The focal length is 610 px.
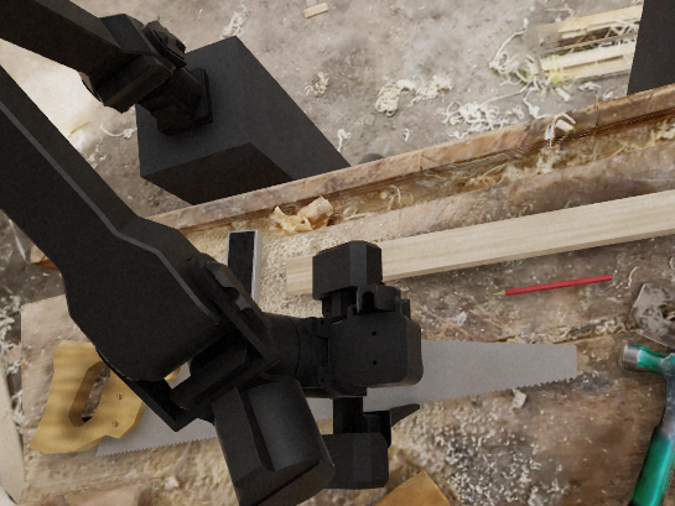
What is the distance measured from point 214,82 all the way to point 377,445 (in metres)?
0.473

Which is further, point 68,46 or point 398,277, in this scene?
point 398,277

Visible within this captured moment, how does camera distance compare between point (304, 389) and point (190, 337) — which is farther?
point (304, 389)

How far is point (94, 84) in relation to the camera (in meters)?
0.575

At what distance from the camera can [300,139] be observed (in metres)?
0.863

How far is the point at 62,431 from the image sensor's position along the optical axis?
2.140 feet

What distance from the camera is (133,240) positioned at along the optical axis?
12.92 inches

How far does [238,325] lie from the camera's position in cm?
34.6

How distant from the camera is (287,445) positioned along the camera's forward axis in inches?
13.39

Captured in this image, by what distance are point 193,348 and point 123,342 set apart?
3.6 centimetres

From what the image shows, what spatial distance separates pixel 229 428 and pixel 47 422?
40.6 centimetres

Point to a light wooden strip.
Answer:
(420, 259)

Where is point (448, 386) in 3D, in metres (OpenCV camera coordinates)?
(0.096, 0.115, 0.517)

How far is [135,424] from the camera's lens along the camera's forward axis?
0.624 metres

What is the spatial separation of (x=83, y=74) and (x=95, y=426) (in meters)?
0.340

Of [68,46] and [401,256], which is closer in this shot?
[68,46]

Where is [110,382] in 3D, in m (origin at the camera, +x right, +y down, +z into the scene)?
(-0.229, 0.133, 0.645)

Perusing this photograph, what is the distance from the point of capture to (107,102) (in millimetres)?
585
